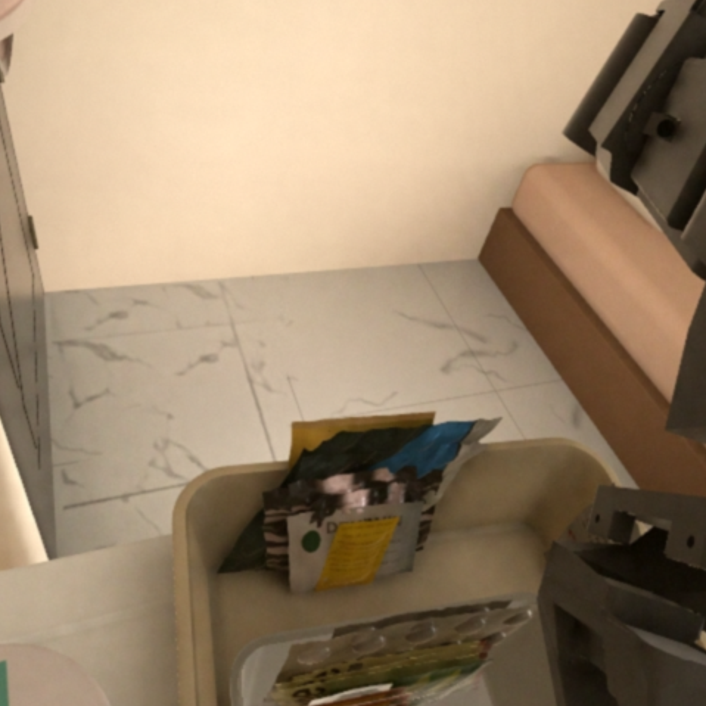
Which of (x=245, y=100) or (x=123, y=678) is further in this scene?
(x=245, y=100)

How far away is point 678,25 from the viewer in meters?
0.311

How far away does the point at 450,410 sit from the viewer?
1834mm

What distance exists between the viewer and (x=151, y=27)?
1405mm

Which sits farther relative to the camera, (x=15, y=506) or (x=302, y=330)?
(x=302, y=330)

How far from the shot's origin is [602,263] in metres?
1.806

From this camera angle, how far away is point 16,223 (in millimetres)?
1365

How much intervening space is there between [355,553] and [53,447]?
54.26 inches

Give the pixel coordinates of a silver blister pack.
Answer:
(504,619)

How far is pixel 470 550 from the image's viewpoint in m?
0.391

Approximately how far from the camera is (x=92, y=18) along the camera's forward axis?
4.439 feet

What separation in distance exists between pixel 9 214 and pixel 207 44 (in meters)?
0.607

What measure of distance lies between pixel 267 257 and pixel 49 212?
64.7 cm

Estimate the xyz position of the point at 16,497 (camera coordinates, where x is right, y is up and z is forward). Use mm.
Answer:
(-473, -203, 881)

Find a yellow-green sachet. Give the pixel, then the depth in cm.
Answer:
(370, 663), 26.6 cm

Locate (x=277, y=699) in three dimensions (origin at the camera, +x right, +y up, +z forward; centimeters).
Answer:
(-3.1, -14.1, 25.6)

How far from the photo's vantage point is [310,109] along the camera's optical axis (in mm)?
1688

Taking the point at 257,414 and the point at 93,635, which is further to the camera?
the point at 257,414

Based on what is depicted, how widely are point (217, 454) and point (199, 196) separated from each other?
731 millimetres

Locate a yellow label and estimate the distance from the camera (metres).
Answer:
[353, 565], 0.343 metres
